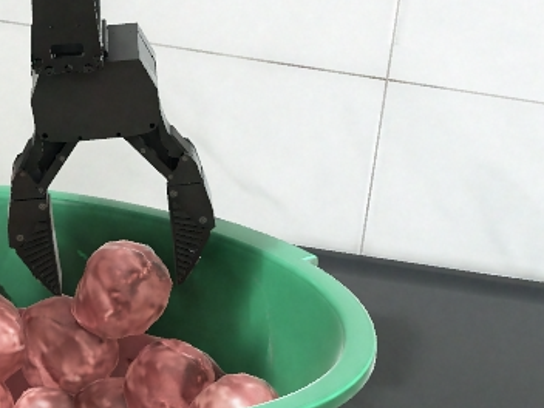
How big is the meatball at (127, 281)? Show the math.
True size ≈ 6.9 cm
Opposite edges: (105, 338), (142, 244)
Apparent size = sqrt((142 - 105)^2 + (338 - 244)^2) = 101 px
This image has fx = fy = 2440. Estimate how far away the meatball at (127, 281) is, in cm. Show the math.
Distance from the camera = focal length * true size / apparent size = 2440 * 6.9 / 101 = 166.7 cm
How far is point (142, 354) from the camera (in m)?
1.617
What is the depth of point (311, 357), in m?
1.570
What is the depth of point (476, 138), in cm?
204.0
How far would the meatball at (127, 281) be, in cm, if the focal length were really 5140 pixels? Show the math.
Distance from the camera = focal length * true size / apparent size = 5140 * 6.9 / 101 = 351.1 cm
